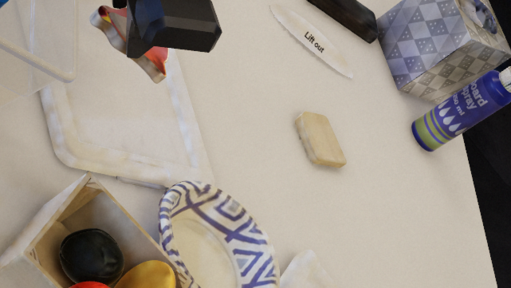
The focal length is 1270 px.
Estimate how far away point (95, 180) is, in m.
1.077
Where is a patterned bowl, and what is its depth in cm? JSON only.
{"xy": [233, 241], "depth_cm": 126.4}
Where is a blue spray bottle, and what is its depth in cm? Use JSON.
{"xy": [444, 127], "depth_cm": 169.5}
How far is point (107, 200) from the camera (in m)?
1.083
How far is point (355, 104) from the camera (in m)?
1.642
